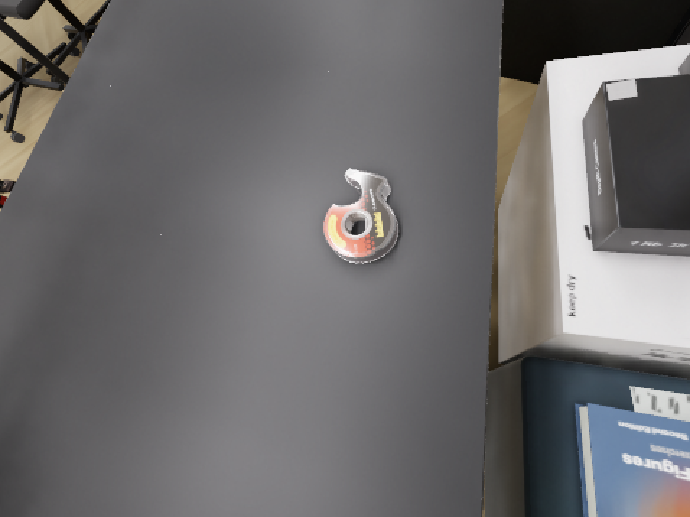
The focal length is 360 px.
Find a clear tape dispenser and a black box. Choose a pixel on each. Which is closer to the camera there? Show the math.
Clear tape dispenser: pixel (371, 247), depth ~ 32.5 cm
Black box: pixel (663, 155), depth ~ 40.1 cm
Depths: 32.5 < 40.1
Answer: clear tape dispenser
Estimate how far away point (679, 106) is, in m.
0.41
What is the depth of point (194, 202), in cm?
44.2
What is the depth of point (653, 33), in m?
0.85
